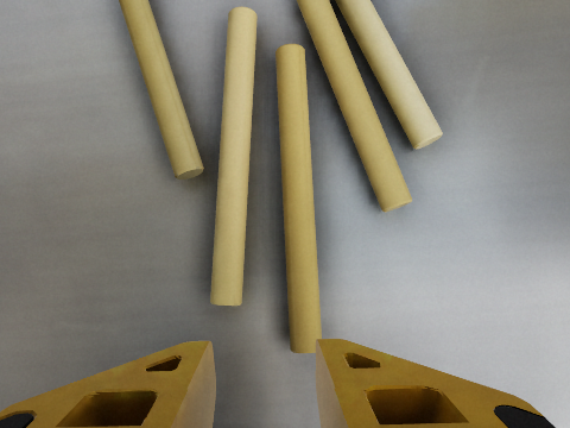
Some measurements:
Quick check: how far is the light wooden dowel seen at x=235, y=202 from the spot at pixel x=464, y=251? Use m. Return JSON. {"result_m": 0.07}
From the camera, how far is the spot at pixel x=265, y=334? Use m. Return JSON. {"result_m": 0.14}
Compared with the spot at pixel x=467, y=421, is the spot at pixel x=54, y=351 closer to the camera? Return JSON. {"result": false}
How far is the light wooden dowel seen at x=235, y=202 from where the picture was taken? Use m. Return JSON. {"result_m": 0.14}
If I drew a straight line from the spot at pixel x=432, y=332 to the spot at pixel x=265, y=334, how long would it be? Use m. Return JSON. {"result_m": 0.05}
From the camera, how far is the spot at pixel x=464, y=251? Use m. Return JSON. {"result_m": 0.14}
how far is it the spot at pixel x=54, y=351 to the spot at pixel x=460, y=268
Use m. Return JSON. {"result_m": 0.12}
